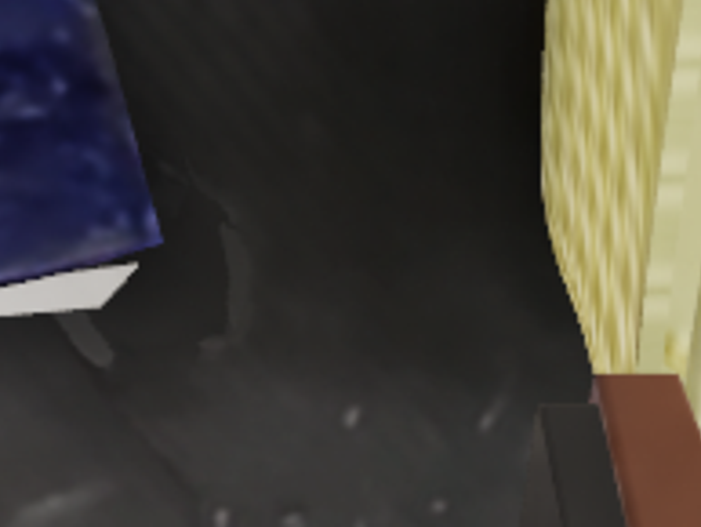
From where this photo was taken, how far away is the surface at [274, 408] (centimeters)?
approximately 28.8 cm
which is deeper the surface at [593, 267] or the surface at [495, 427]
the surface at [495, 427]
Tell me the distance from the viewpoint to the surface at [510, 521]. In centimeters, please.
approximately 29.8 cm
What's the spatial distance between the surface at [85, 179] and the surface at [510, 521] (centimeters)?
approximately 6.3 cm
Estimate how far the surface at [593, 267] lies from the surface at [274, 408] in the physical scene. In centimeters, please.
approximately 5.7 cm
